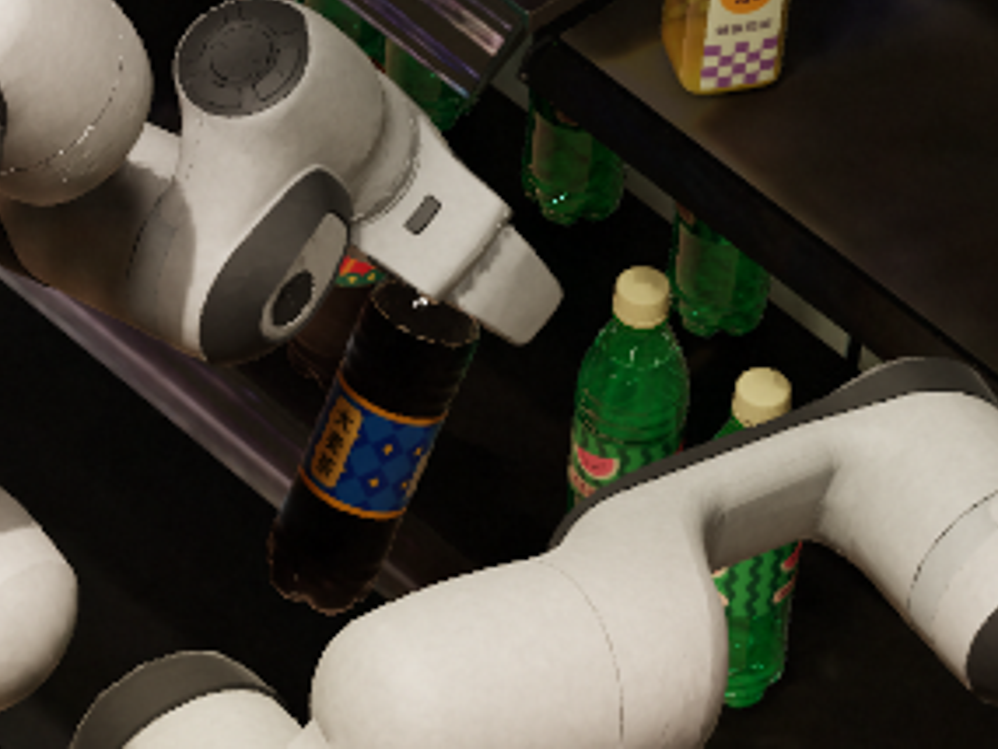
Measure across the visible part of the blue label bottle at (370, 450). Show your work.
True size ≈ 6.2 cm
Edge pixels: (315, 428), (423, 472)
Apparent size = √((423 - 315)² + (472 - 428)²) = 117 px
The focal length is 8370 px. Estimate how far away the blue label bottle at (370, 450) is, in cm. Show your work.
Depth = focal length · true size / apparent size = 8370 · 6.2 / 117 = 443.5 cm
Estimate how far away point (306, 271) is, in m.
4.180
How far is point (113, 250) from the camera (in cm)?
417.9
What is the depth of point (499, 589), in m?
3.591
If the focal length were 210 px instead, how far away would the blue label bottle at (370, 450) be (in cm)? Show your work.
Depth = focal length · true size / apparent size = 210 · 6.2 / 117 = 11.1 cm
